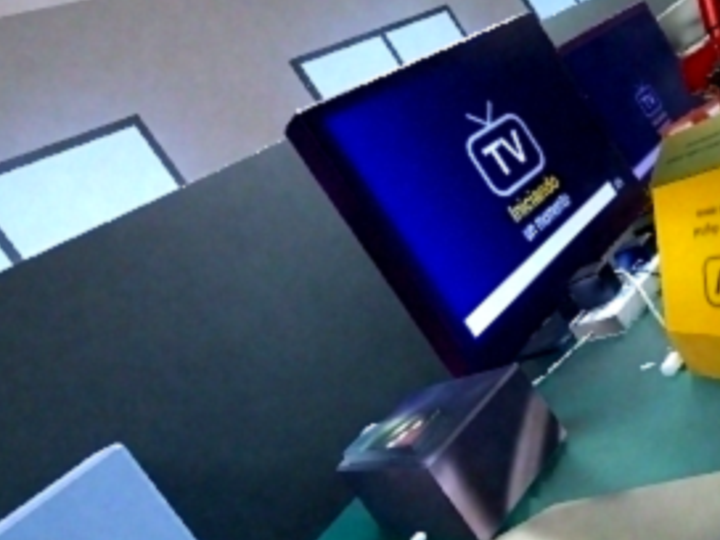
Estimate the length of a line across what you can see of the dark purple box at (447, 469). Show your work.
Real size ~ 28.4 cm
Endpoints: (386, 531), (534, 384)
Apparent size = sqrt((534 - 386)**2 + (531 - 384)**2) = 209 px
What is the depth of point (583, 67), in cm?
123.7
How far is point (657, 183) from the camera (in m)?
0.59
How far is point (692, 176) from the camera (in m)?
0.54
